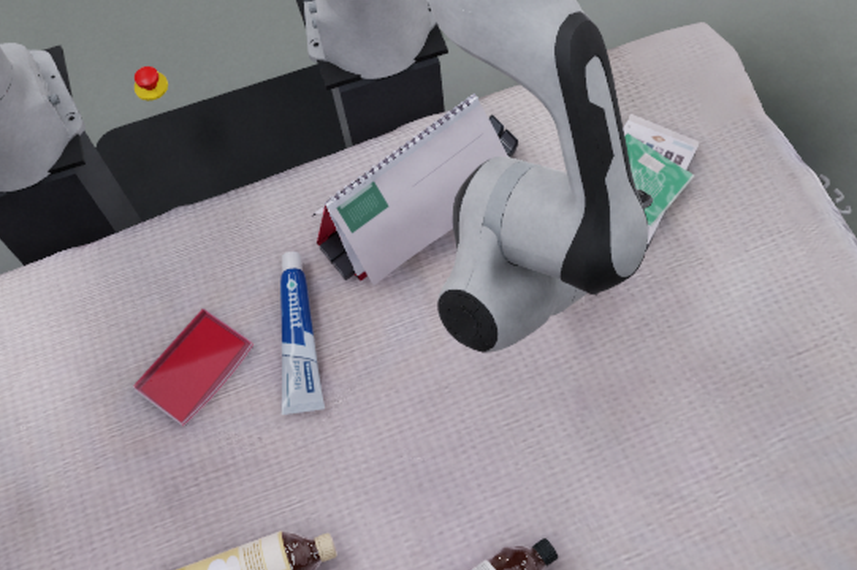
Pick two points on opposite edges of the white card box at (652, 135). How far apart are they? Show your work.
Real size ≈ 9.2 cm
Opposite edges: (627, 123), (693, 156)
Apparent size = √((693 - 627)² + (156 - 123)²) = 74 px
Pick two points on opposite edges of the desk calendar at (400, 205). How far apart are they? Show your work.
Real size ≈ 21.9 cm
Opposite edges: (344, 246), (497, 136)
Apparent size = √((497 - 344)² + (246 - 136)²) = 188 px
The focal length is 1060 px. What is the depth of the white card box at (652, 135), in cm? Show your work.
Distance from the camera = focal length × real size / apparent size = 1060 × 9.2 / 74 = 131.8 cm
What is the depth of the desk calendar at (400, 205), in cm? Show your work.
Distance from the camera = focal length × real size / apparent size = 1060 × 21.9 / 188 = 123.5 cm
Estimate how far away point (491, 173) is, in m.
0.979
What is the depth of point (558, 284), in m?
1.036
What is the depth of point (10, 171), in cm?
134.7
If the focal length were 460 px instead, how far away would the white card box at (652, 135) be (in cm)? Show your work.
Distance from the camera = focal length × real size / apparent size = 460 × 9.2 / 74 = 57.2 cm
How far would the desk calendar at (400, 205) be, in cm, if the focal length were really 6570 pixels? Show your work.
Distance from the camera = focal length × real size / apparent size = 6570 × 21.9 / 188 = 765.3 cm
